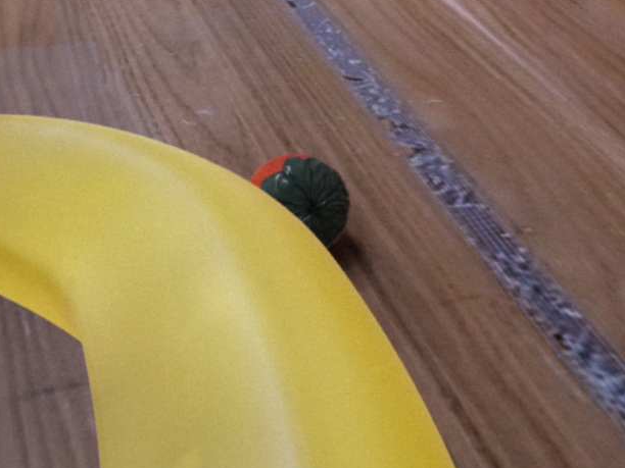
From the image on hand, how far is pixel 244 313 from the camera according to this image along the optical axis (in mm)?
97

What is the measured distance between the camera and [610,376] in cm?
32.3

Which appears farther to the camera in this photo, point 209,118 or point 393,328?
point 209,118

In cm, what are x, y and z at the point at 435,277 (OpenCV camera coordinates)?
(5.0, 1.8, 36.7)

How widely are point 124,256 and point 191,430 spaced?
3.2cm

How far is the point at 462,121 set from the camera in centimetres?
47.3

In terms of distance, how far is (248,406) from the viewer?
87mm

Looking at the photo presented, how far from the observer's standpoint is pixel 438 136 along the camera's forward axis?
46.1 centimetres

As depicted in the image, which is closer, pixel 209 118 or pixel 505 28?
pixel 209 118

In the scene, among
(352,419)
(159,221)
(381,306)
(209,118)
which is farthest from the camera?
(209,118)

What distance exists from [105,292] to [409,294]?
256 millimetres

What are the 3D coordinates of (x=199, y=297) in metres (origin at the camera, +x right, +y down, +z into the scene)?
(-0.013, 0.007, 0.101)

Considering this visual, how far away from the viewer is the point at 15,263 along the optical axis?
0.418 feet

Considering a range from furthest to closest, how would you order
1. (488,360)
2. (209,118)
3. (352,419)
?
(209,118) → (488,360) → (352,419)

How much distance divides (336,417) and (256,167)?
35.1cm

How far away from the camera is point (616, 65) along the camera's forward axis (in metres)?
0.532

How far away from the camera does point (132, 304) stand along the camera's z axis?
0.349ft

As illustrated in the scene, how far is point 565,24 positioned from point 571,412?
34.1cm

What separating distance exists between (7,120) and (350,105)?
1.179ft

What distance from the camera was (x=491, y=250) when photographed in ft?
1.257

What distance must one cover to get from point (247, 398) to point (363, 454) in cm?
1.3

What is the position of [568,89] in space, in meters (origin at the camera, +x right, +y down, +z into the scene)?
(0.143, -0.081, 0.506)
